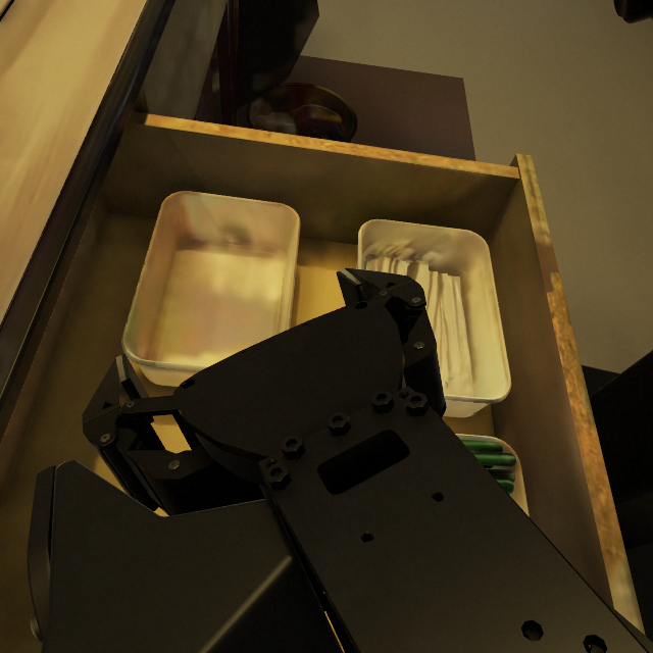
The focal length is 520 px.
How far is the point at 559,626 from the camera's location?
0.08 metres

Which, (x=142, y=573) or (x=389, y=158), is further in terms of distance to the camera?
(x=389, y=158)

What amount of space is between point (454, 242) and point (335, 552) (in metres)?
0.57

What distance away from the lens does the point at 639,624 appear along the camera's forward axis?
0.35 meters

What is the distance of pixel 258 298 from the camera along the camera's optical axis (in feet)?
2.01

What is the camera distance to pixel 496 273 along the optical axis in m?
0.61

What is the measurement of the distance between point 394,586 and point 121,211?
0.65 m

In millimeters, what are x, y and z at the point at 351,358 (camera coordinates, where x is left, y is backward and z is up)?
(-7, -155, -10)

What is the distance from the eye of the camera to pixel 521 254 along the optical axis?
1.794 ft

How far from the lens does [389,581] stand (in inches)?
3.57

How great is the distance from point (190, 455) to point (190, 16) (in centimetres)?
74.7

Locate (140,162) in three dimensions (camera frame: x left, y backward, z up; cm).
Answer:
(20.7, -57.9, 18.2)

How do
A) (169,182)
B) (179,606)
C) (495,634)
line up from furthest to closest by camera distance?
(169,182), (179,606), (495,634)

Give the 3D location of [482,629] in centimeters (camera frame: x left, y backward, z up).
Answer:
(-2.4, -8.1, -4.7)

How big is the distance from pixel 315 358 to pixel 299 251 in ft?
1.68

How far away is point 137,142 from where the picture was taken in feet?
1.82

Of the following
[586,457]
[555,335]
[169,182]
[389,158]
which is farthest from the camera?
[169,182]

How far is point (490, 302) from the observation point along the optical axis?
57.7 centimetres

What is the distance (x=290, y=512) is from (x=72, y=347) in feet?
1.69

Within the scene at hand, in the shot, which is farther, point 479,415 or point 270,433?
point 479,415

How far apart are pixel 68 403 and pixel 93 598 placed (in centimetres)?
46.2

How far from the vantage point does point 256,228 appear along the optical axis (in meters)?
0.63

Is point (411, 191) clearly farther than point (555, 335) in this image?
Yes
